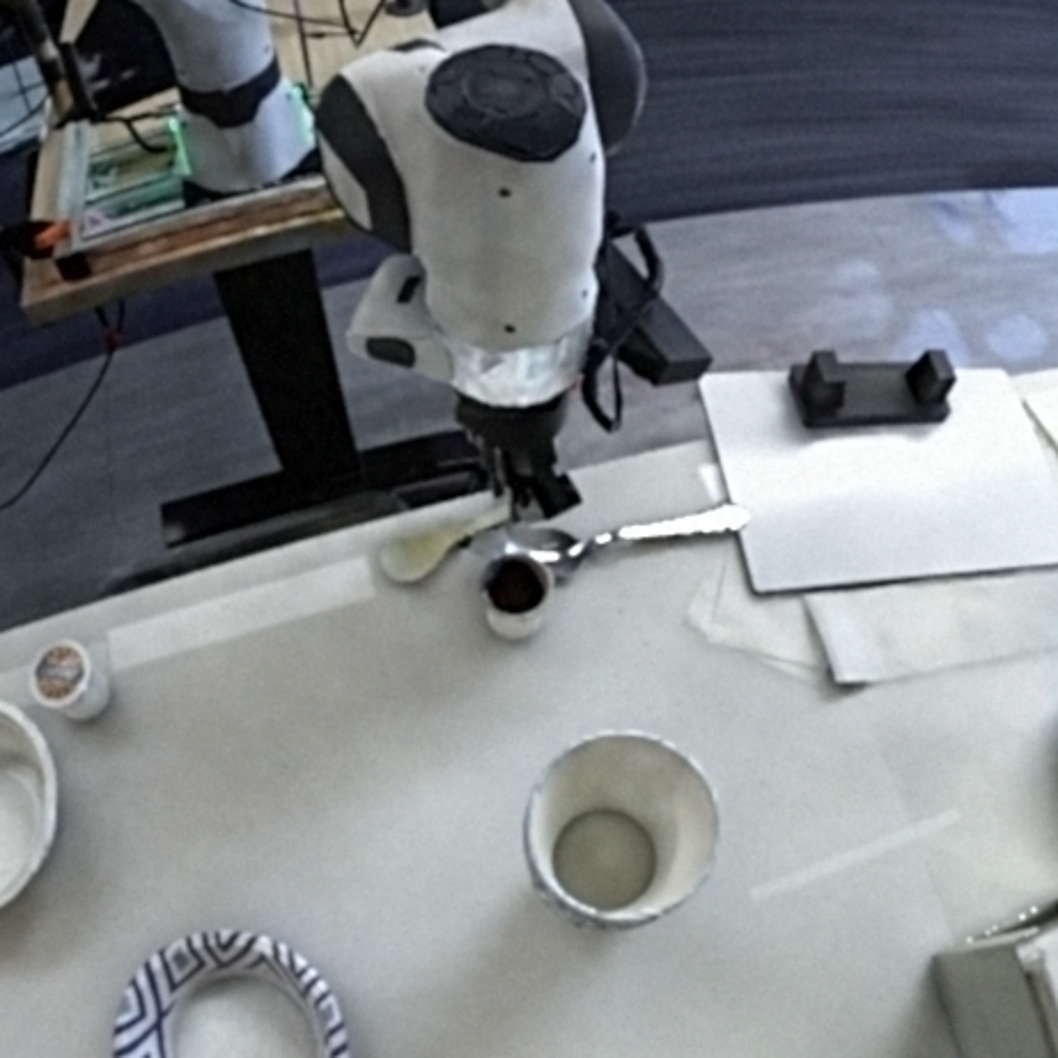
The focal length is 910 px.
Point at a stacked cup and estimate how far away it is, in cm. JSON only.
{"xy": [597, 815], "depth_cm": 50.9}
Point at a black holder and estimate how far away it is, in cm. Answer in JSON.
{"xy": [825, 389], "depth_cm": 66.6}
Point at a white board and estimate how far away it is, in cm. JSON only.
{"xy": [848, 535], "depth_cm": 66.1}
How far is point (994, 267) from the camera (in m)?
1.995
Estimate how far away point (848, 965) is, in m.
0.547
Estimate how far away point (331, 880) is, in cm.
56.4
